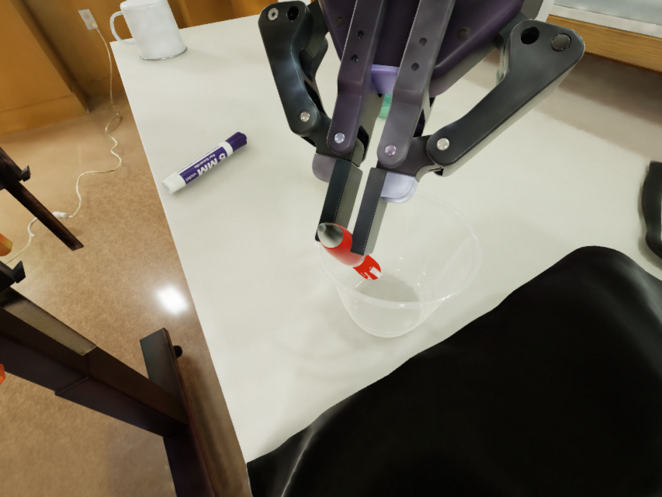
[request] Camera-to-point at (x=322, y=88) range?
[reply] About 0.516 metres.
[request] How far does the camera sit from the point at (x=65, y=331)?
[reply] The depth is 0.348 metres.
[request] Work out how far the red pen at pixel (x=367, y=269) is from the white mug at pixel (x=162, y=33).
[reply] Roughly 0.713 metres.
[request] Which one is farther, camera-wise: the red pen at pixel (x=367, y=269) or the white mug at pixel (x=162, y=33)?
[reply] The white mug is deeper.
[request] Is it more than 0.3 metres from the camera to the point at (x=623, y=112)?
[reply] Yes.
